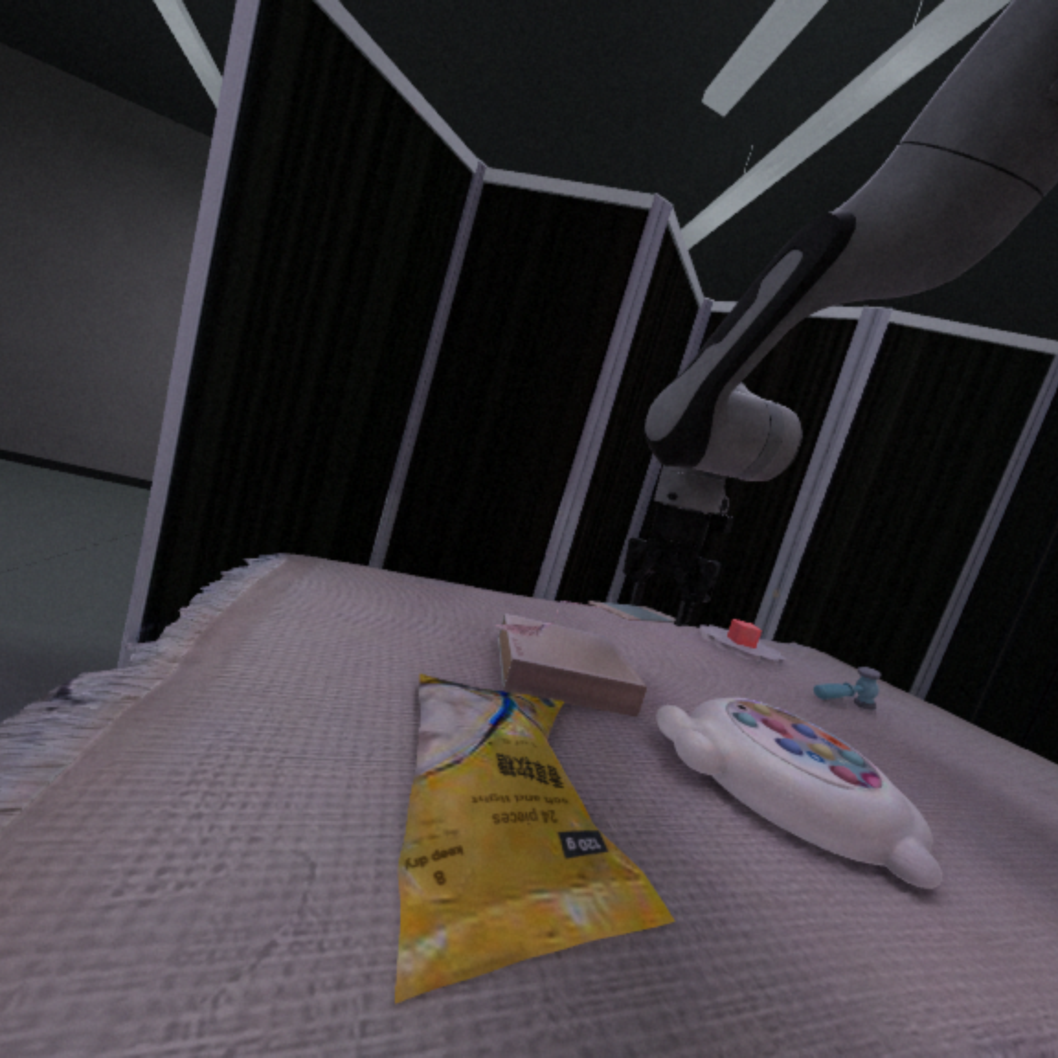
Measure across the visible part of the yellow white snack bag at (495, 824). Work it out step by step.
Real size ~ 22.5 cm
Edges: (453, 681), (534, 956)
Size in the image = sqrt((534 - 453)**2 + (956 - 681)**2) = 287 px
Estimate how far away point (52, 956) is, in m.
0.17
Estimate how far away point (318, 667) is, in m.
0.42
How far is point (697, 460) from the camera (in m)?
0.46
